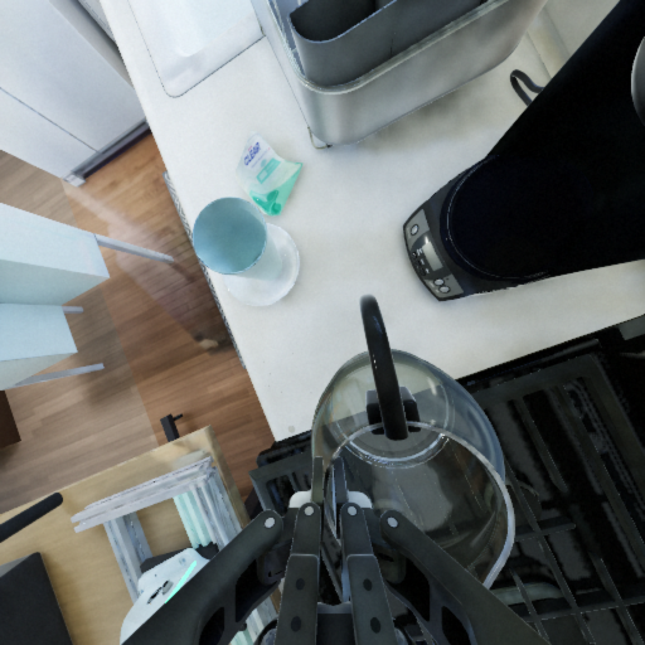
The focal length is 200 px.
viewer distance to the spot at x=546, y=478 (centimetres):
32
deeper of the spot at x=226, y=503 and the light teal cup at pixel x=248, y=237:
spot at x=226, y=503
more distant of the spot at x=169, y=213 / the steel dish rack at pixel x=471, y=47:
spot at x=169, y=213
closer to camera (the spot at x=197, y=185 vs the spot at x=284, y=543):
spot at x=284, y=543
